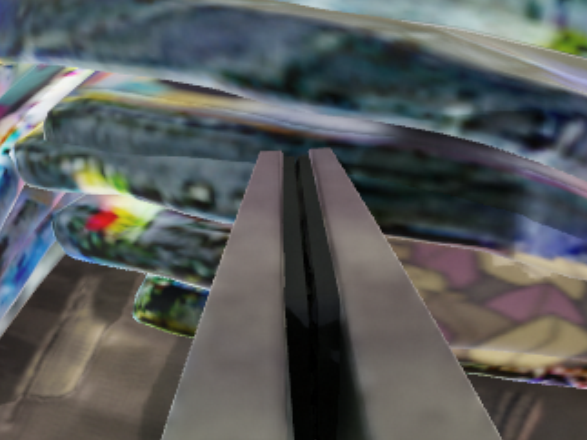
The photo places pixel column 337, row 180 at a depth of sixty millimetres.
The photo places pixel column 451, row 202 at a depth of seventy-four millimetres.
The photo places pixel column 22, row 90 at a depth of one hundred thirty-two millimetres.
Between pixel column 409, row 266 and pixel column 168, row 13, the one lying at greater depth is pixel column 409, row 266.
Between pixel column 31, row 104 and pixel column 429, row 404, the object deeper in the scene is pixel column 31, row 104.
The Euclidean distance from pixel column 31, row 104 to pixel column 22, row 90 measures nineteen millimetres.
